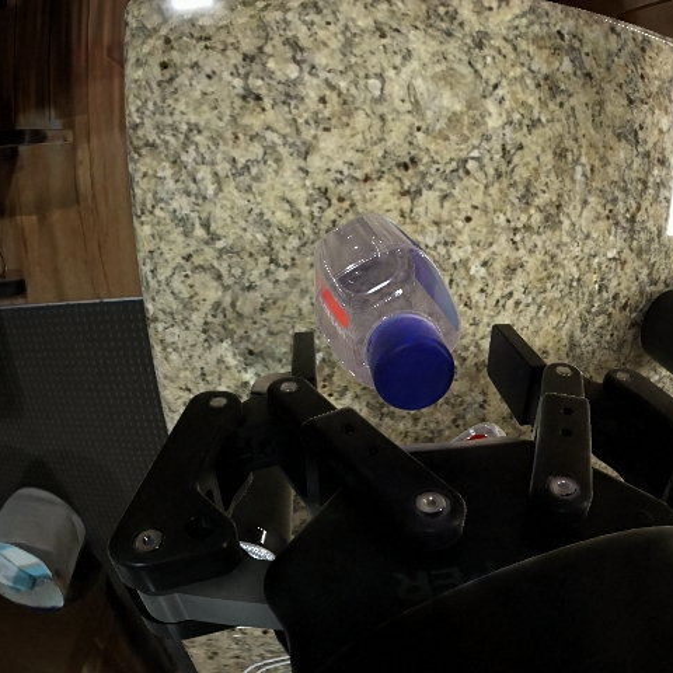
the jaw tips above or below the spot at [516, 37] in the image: Below.
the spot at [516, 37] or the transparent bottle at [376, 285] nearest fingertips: The transparent bottle at [376, 285].
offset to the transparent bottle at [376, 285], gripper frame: Left: 6 mm, up: 15 mm, forward: 26 mm.
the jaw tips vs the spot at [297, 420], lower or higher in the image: Higher.
